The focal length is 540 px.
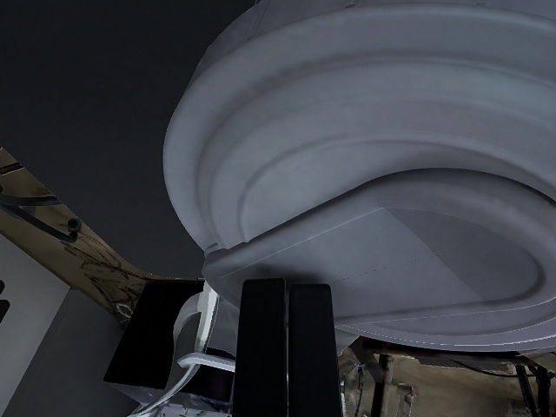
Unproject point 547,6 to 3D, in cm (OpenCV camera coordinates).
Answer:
(2.8, -2.1, 5.5)

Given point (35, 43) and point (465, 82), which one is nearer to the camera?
point (465, 82)

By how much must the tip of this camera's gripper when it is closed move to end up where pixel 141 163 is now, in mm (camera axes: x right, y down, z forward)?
(-130, -62, 401)

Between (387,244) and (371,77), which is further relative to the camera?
(387,244)

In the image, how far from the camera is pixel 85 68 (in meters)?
0.417

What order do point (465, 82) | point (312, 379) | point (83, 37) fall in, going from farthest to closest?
point (83, 37), point (312, 379), point (465, 82)

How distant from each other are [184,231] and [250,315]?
50.6 centimetres

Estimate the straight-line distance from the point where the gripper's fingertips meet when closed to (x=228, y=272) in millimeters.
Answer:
14

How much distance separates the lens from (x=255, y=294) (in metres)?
0.092

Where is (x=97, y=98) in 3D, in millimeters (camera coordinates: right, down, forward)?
(-149, -91, 443)

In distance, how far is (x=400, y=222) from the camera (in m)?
0.078

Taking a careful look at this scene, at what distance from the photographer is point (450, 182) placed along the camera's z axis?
6.8cm

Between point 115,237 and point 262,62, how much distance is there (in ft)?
1.989

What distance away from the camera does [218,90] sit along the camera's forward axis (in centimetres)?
7.3

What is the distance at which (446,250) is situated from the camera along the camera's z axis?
0.080 meters

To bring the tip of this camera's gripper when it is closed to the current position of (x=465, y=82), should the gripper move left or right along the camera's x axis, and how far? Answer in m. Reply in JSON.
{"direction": "right", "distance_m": 0.019}

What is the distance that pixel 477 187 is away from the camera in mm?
67

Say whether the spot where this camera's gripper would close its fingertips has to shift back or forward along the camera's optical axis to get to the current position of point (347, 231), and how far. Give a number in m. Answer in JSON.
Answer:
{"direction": "back", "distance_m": 0.019}

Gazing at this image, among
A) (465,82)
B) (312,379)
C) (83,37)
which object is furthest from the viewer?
(83,37)

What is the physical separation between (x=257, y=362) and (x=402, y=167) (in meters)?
0.037

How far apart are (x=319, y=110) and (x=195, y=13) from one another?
0.311 m

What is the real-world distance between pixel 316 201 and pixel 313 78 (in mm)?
22

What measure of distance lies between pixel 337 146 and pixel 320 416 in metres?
0.038

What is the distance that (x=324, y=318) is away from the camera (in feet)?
0.292

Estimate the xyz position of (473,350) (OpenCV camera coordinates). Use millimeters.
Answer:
(42, 31, 116)

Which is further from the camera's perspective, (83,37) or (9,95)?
(9,95)

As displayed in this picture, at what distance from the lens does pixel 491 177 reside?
0.068 m
